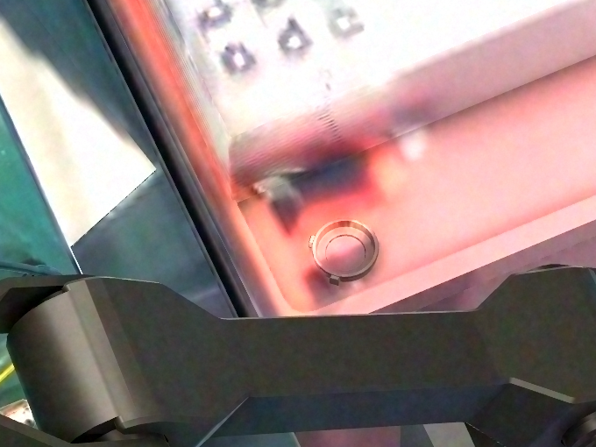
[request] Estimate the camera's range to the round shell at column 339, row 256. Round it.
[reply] 1.9 m
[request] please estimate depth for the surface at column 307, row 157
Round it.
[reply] 1.9 m
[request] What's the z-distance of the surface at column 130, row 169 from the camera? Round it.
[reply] 1.9 m
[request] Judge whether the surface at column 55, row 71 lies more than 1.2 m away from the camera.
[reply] yep
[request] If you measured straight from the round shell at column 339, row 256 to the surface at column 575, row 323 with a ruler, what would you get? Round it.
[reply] 0.4 m
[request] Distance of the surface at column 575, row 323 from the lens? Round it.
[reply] 1.5 m
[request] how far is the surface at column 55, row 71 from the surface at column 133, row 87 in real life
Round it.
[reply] 0.1 m
